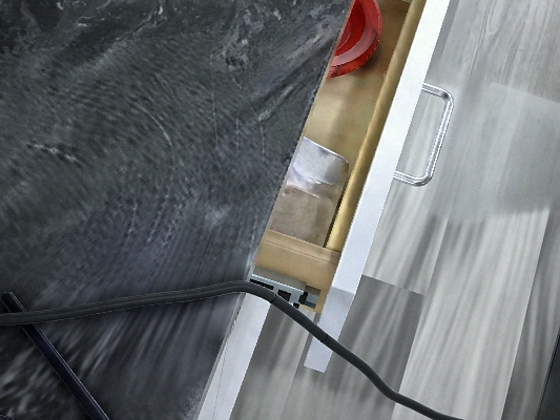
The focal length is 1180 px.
<question>How far back from the lens is the cord @ (76, 312)? Answer in centimetres.</question>
<answer>around 77.0 centimetres</answer>
<question>How far back from the lens is the point at (455, 396)? Answer in centimetres.</question>
<answer>around 172.3 centimetres</answer>
<question>How far back from the lens is the dark blue pen @ (37, 335)? Answer in centimetres.</question>
<answer>around 76.8 centimetres</answer>
<question>How far back from the lens is the point at (315, 233)? Answer in centimetres.</question>
<answer>around 97.9 centimetres</answer>
<question>How far back from the lens is the point at (9, 88)? Answer in centimetres.</question>
<answer>around 87.0 centimetres</answer>
<question>How far back from the lens is the point at (420, 150)? Answer in centimetres.</question>
<answer>around 193.0 centimetres</answer>
